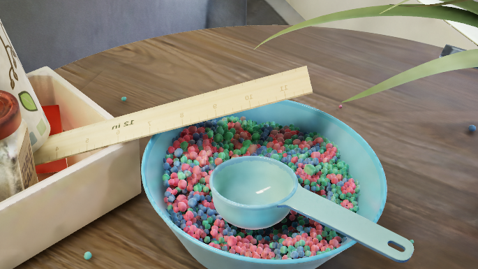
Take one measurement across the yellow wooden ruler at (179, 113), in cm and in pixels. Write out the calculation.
Physical size ≈ 21.5 cm
Endpoints: (35, 151), (309, 79)
Size in pixels = sqrt((309 - 35)^2 + (151 - 79)^2) = 283 px
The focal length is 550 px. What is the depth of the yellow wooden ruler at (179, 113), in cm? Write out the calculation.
Distance from the camera = focal length * physical size / size in pixels = 550 * 21.5 / 283 = 41.8 cm
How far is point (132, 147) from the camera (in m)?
0.423
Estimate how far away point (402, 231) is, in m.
0.448
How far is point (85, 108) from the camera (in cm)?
45.4
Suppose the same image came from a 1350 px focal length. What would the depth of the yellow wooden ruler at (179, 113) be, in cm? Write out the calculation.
Distance from the camera = focal length * physical size / size in pixels = 1350 * 21.5 / 283 = 102.6 cm
